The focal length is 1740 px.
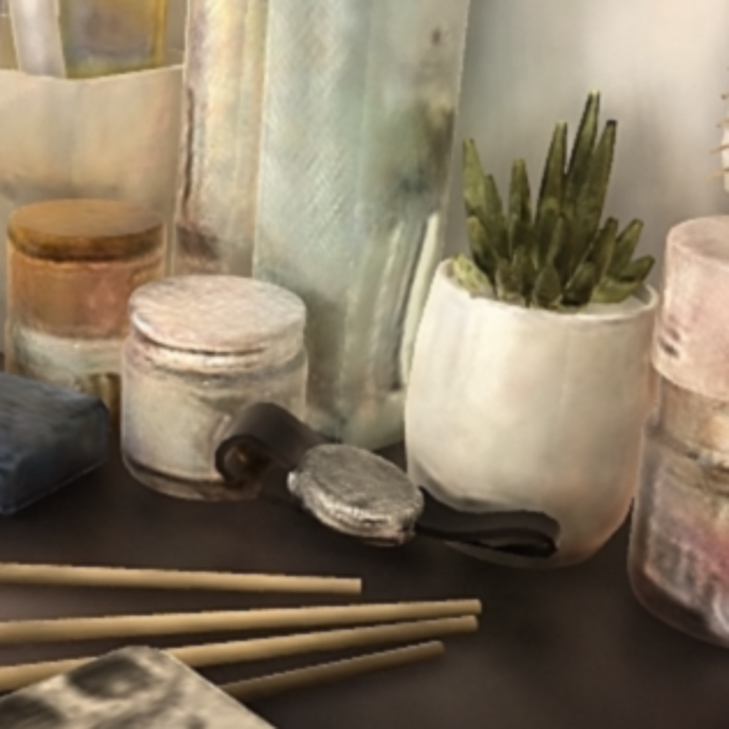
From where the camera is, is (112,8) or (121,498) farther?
(112,8)

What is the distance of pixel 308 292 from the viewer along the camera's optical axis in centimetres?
54.9

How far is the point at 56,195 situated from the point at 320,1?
0.13m

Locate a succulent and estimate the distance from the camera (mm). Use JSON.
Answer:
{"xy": [556, 292], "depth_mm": 469}

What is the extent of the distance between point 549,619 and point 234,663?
0.09m

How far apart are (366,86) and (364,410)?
0.348 feet

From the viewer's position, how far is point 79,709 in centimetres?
38.5

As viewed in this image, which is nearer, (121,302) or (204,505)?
(204,505)

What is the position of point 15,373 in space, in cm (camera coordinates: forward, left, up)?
(57.0, 11.5, -0.3)

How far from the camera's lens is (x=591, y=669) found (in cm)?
45.2

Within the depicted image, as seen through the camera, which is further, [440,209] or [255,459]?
[440,209]

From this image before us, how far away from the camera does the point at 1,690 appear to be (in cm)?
41.4

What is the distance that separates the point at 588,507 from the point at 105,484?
147mm

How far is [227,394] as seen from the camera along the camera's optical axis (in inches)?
20.10

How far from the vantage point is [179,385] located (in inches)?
20.09

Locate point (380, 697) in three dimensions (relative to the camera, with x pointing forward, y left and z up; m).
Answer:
(0.430, -0.004, -0.081)

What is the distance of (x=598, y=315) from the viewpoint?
1.552 ft

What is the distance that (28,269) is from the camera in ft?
1.81

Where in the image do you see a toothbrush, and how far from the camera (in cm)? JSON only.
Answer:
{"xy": [40, 28], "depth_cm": 58.5}
